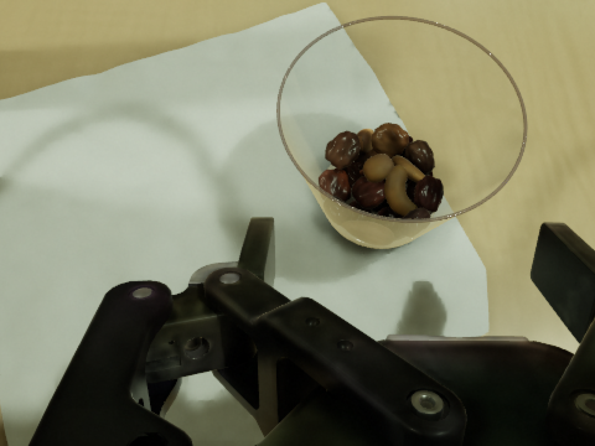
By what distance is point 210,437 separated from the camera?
193mm

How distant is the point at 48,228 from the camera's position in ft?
0.757

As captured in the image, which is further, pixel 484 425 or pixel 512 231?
pixel 512 231

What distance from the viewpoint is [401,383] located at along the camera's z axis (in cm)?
7.8

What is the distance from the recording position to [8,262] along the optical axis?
8.87 inches

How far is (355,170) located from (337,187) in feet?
0.039

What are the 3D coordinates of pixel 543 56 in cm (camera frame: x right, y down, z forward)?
(13.9, -9.4, 27.0)

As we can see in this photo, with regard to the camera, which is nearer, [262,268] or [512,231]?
[262,268]

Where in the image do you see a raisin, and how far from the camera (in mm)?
(414, 155), 221 mm

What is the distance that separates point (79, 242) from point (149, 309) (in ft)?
0.459

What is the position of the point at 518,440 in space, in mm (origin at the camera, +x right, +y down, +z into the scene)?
(34, 34, 75)

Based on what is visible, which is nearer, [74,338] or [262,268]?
[262,268]

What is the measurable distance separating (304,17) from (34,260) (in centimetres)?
18.5

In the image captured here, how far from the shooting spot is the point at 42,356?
8.18 inches

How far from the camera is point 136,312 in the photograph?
0.340 ft

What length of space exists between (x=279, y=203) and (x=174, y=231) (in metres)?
0.050

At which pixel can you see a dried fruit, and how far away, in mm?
(374,193), 217 mm

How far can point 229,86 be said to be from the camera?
0.860ft

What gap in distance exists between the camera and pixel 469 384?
0.283 ft
